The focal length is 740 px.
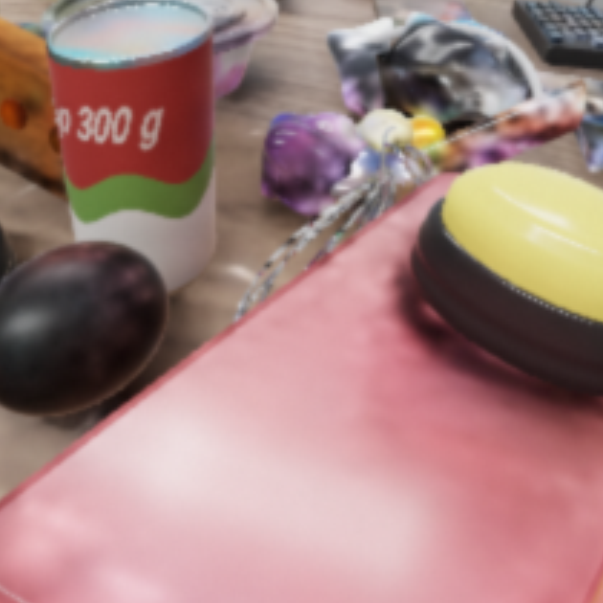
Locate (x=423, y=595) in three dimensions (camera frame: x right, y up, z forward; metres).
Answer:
(0.028, -0.063, 0.150)

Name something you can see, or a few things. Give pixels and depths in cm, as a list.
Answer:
- yellow buzzer (512, 248): 18.8 cm

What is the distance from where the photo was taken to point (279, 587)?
149 mm

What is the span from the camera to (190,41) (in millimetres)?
239

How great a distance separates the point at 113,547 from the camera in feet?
0.499

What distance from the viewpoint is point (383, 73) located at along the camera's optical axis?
0.419 metres

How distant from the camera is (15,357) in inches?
8.37

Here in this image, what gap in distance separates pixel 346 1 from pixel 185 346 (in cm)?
42.4

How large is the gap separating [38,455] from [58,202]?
154mm

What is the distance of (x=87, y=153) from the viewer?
0.250 meters

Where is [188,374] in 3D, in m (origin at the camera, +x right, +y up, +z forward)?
(-0.030, -0.019, 0.192)

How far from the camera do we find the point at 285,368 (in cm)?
19.6

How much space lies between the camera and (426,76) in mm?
405

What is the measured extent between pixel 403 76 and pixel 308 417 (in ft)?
0.936
